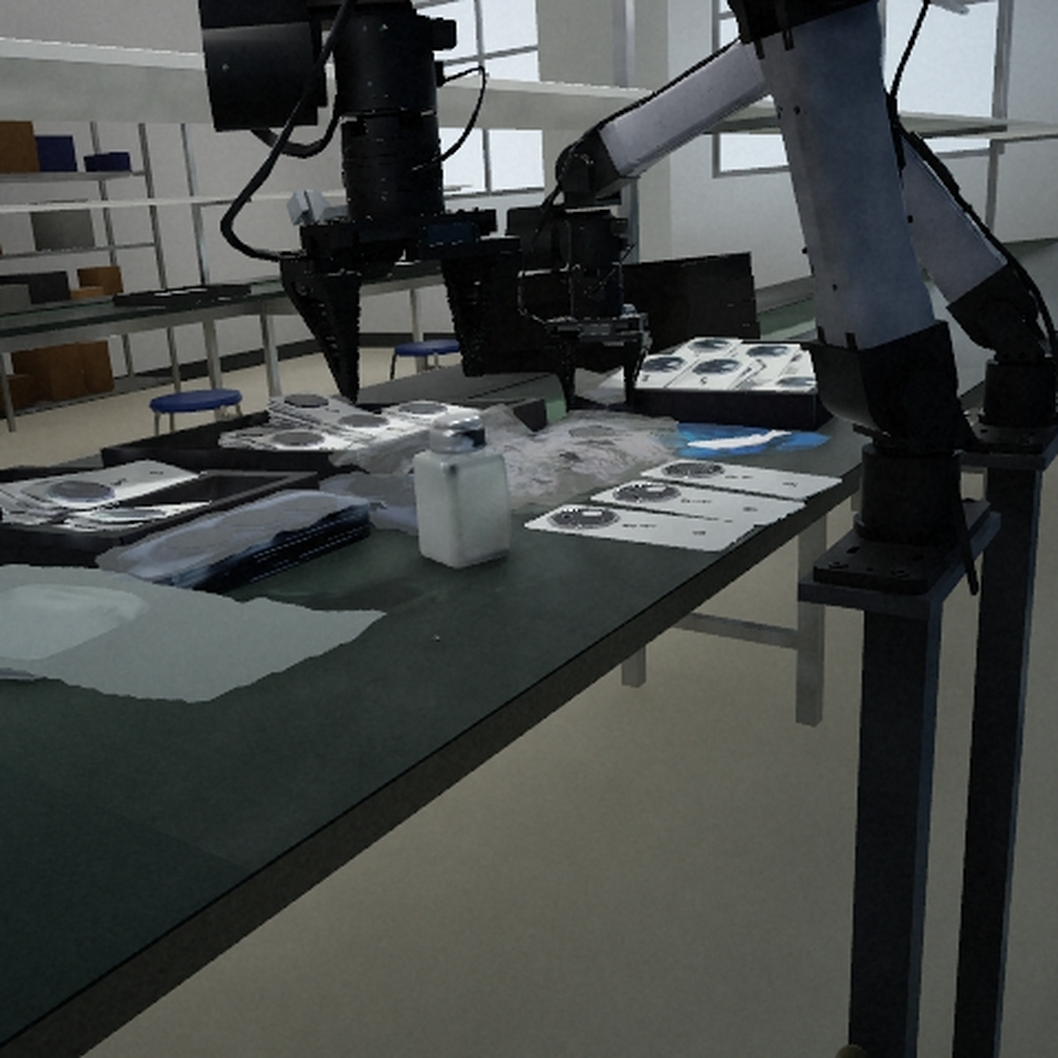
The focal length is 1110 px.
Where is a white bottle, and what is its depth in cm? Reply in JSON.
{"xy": [446, 492], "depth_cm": 79.4}
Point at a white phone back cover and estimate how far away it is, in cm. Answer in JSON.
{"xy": [651, 492], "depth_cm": 96.7}
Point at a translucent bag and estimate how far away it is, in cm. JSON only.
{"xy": [166, 629], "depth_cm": 69.2}
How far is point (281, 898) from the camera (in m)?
0.47
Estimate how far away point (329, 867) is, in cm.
48.9
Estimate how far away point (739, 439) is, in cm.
112.7
